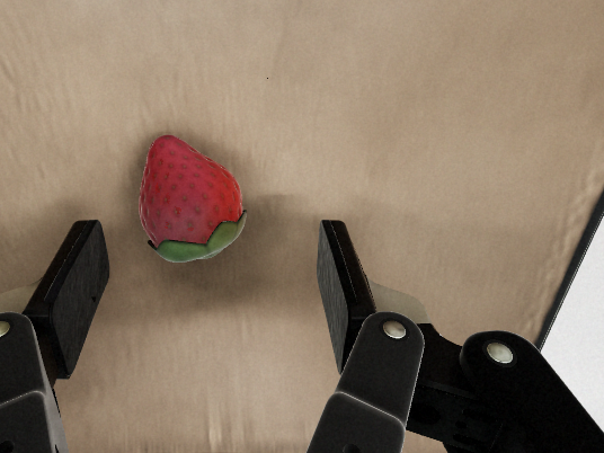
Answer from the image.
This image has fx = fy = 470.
Question: i need the depth for pixel (x=392, y=28)
[mm]
Answer: 119

Question: In the wrist camera image, what side-to-side and up-down translation aligns the tool tip with pixel (x=6, y=200)? [mm] Use signs: + is right and up.
Answer: (-64, +8)

Question: From the fingertips, how far forward (along the gripper axis) is pixel (x=6, y=200)? [mm]
Answer: 7

Question: fingertips—pixel (x=187, y=328) distance? [mm]
Answer: 50

